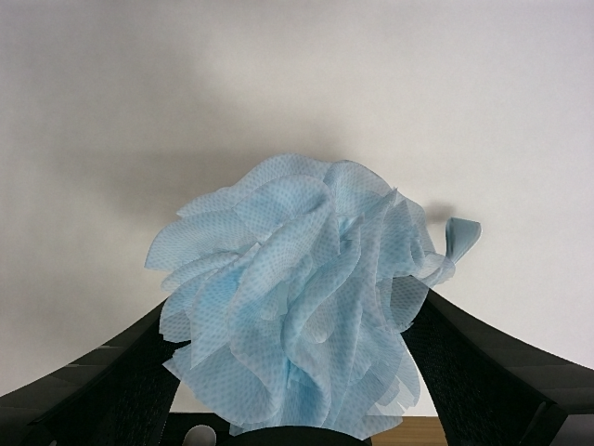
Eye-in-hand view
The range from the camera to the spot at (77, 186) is 0.153 m.
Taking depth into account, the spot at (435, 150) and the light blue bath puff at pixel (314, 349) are 0.135 m apart.
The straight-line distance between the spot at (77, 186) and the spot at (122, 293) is 0.086 m.
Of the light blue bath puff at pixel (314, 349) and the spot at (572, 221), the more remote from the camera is the spot at (572, 221).
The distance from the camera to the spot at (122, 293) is 0.187 m.
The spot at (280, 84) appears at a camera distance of 0.129 m.
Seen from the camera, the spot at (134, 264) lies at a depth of 0.177 m.
